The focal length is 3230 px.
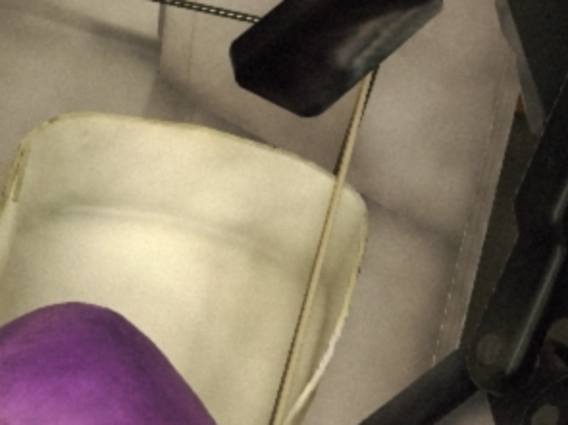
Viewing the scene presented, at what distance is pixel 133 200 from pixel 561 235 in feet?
0.709

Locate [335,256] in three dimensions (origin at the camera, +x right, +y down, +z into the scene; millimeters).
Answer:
(11, 9, 686)

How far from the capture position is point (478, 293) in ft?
7.413

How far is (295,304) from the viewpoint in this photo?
687 mm

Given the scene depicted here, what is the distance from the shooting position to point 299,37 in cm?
57.2

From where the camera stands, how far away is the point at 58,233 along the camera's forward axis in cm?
69.0

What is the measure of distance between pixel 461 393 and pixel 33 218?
0.205m

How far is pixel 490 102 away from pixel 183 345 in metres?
0.087

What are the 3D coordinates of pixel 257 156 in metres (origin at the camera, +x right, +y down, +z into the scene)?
(-0.006, -0.012, 0.684)

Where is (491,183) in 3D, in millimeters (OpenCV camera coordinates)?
(41, -6, 643)

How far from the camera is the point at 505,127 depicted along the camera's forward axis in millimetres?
652

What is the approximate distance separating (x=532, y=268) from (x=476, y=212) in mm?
144

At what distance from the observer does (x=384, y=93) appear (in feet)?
2.357

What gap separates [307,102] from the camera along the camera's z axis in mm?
586

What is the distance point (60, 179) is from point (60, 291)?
0.083 feet

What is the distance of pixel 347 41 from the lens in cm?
57.5

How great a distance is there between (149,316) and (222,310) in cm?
1.6

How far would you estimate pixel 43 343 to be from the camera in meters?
0.585
